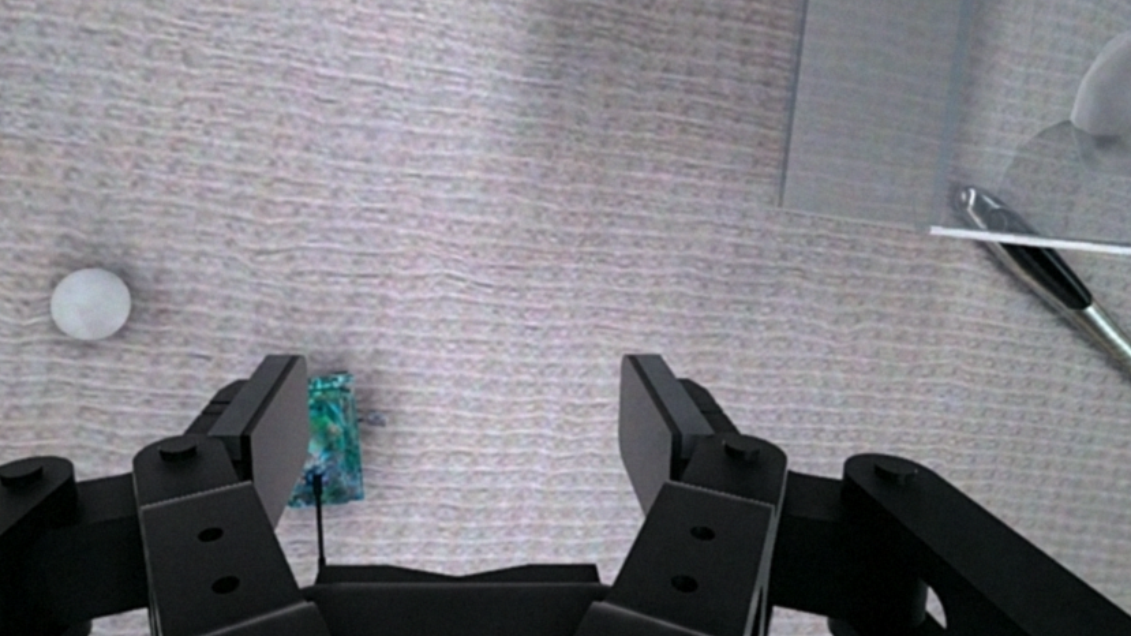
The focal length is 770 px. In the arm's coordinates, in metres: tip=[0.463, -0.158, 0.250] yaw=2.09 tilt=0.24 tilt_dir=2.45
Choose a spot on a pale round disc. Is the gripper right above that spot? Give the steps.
Pale round disc: pixel (92, 309)
Going straight down, the gripper lands at: (382, 271)
Gap right in the picture ≈ -0.099 m
Gap up in the picture ≈ -0.004 m
Picture right, in the arm's axes = (cos(yaw), sin(yaw)) = (cos(2.09), sin(2.09)) = (-0.496, 0.868)
Picture up, in the arm's axes = (-sin(yaw), cos(yaw)) = (-0.868, -0.496)
Move = gap right · picture right + gap up · picture up = -0.099 · (-0.496, 0.868) + (-0.004) · (-0.868, -0.496) = (0.053, -0.084) m
Target = tip + move = (0.463, -0.158) + (0.053, -0.084) = (0.516, -0.242) m
Distance to move = √(0.053² + (-0.084)²) = 0.099 m
Lined up (within 0.02 m)? 0.099 ≥ 0.02, so no
